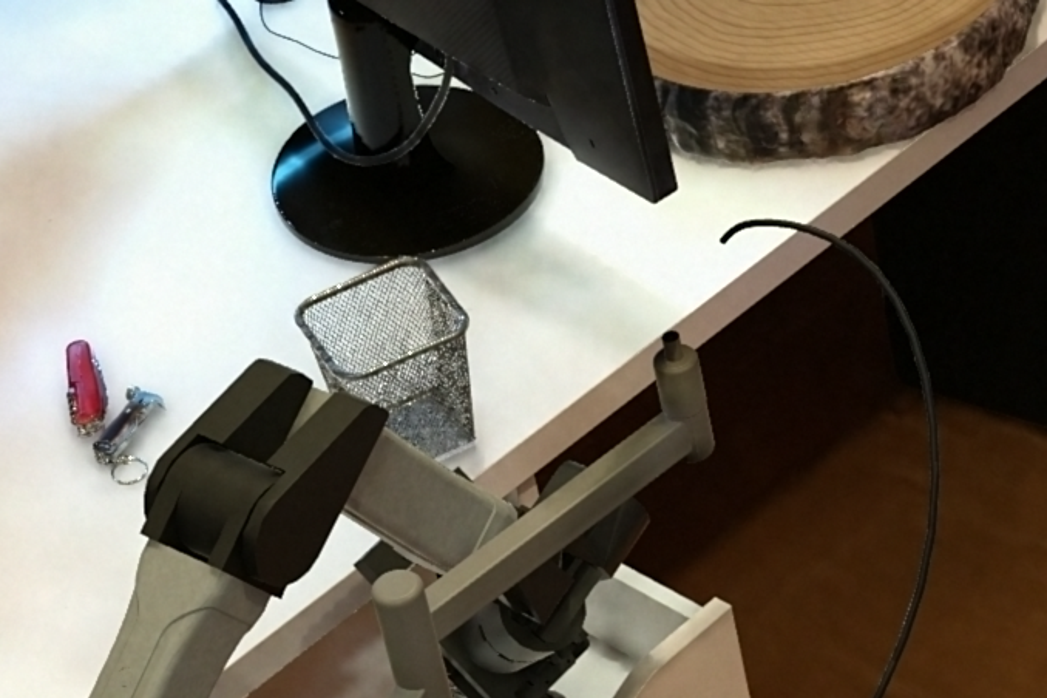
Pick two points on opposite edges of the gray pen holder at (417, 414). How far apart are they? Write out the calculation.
Physical size ~ 13.5 cm
Opposite edges: (364, 273), (446, 456)
Size in pixels = sqrt((446 - 364)**2 + (456 - 273)**2) = 201 px
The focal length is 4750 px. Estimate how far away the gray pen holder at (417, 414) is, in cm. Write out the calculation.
Distance = focal length * physical size / size in pixels = 4750 * 13.5 / 201 = 319.0 cm
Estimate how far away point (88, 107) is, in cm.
357.1
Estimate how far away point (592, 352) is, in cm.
326.5
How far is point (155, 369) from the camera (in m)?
3.32
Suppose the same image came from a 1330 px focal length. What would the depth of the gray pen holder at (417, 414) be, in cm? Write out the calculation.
Distance = focal length * physical size / size in pixels = 1330 * 13.5 / 201 = 89.3 cm
